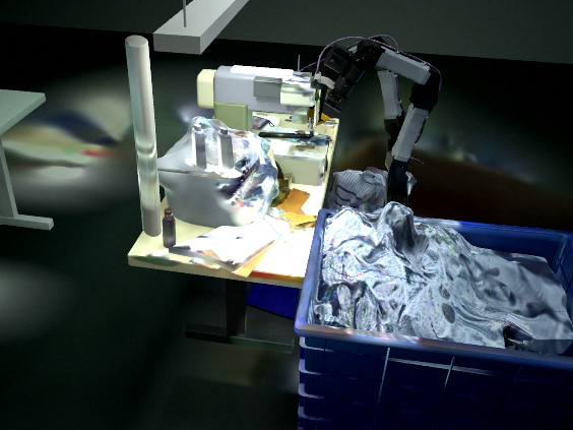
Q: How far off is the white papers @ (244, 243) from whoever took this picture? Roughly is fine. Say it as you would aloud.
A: one hundred eighty-nine centimetres
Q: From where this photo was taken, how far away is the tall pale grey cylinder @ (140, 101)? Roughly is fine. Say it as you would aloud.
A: one hundred sixty-eight centimetres
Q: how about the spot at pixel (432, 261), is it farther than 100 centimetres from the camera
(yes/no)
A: yes
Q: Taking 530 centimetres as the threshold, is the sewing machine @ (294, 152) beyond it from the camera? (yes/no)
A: no
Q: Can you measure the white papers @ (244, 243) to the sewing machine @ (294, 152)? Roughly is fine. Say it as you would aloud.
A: forty-nine centimetres
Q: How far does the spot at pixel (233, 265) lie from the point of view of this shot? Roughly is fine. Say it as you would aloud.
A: one hundred seventy-nine centimetres
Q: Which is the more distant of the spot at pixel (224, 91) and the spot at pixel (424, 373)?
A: the spot at pixel (224, 91)
